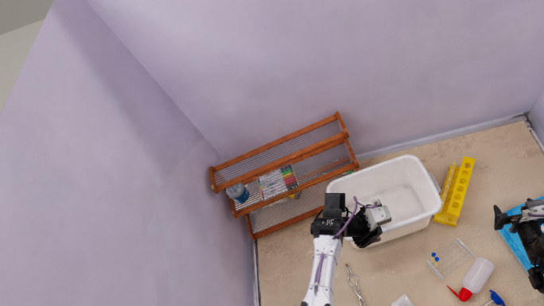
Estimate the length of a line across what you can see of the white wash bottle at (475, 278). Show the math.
Physical size ≈ 11.1 cm
Edge pixels: (468, 289), (488, 259)
Size in pixels = √((488 - 468)² + (289 - 259)²) = 36 px
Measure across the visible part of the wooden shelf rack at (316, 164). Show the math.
Physical size ≈ 49.7 cm
Edge pixels: (230, 205), (353, 151)
Size in pixels = √((353 - 230)² + (205 - 151)²) = 134 px
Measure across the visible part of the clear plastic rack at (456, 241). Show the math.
Physical size ≈ 13.6 cm
Edge pixels: (433, 271), (466, 246)
Size in pixels = √((466 - 433)² + (271 - 246)²) = 41 px
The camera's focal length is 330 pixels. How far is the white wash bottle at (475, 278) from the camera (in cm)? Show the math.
Distance from the camera = focal length × physical size / size in pixels = 330 × 11.1 / 36 = 101.8 cm
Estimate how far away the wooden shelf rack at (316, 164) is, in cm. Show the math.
Distance from the camera = focal length × physical size / size in pixels = 330 × 49.7 / 134 = 122.4 cm
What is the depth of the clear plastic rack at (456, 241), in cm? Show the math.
Distance from the camera = focal length × physical size / size in pixels = 330 × 13.6 / 41 = 109.5 cm
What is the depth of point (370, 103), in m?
1.150
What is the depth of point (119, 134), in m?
0.745
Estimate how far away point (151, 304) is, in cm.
71.3
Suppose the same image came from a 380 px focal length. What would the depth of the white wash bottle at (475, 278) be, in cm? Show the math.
Distance from the camera = focal length × physical size / size in pixels = 380 × 11.1 / 36 = 117.2 cm
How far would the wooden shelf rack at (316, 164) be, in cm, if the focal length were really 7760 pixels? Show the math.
Distance from the camera = focal length × physical size / size in pixels = 7760 × 49.7 / 134 = 2878.1 cm
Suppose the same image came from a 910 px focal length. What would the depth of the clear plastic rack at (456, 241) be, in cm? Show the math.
Distance from the camera = focal length × physical size / size in pixels = 910 × 13.6 / 41 = 301.9 cm
